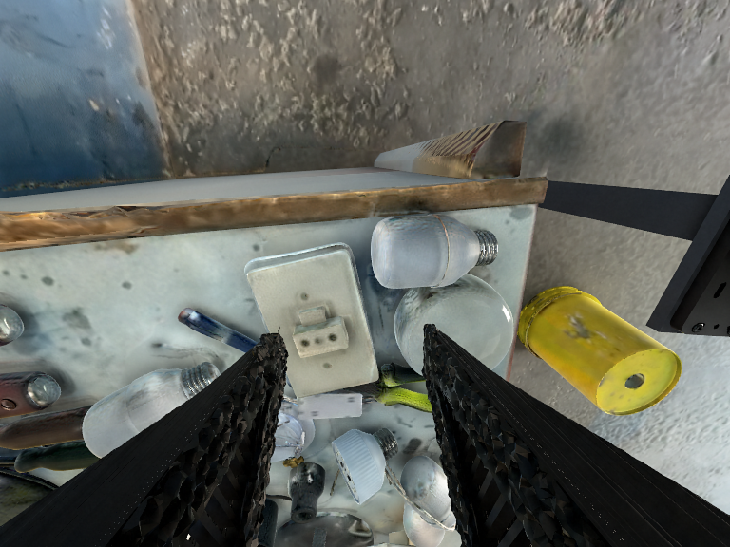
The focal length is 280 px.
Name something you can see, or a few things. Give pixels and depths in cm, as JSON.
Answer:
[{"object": "white bulb", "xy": [401, 263], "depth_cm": 16.4}, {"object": "cream wall plate", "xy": [335, 347], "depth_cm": 19.1}, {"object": "yellow bucket", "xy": [581, 328], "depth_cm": 90.5}, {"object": "blue tester screwdriver", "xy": [220, 330], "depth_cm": 21.4}]

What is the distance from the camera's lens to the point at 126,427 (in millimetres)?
193

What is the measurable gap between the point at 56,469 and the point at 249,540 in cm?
31.1

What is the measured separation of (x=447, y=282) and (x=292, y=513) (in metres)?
0.26

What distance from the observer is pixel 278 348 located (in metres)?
0.09

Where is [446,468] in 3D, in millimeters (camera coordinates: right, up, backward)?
(23, -56, -80)

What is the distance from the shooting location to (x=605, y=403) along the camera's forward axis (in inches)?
33.55

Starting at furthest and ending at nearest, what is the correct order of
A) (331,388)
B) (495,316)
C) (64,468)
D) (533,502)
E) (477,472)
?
(64,468)
(331,388)
(495,316)
(477,472)
(533,502)

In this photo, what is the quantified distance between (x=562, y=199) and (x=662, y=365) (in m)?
0.80

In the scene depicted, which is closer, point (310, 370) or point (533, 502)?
point (533, 502)

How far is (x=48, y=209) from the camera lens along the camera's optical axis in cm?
19.9

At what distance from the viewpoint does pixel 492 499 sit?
0.07 metres

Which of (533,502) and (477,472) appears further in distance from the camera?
(477,472)

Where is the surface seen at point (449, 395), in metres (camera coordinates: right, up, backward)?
(0.022, -0.032, -0.073)

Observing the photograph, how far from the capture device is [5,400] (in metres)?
0.21

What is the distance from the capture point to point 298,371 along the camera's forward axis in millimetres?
210

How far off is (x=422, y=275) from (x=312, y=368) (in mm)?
110

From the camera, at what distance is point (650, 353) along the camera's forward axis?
0.79 metres
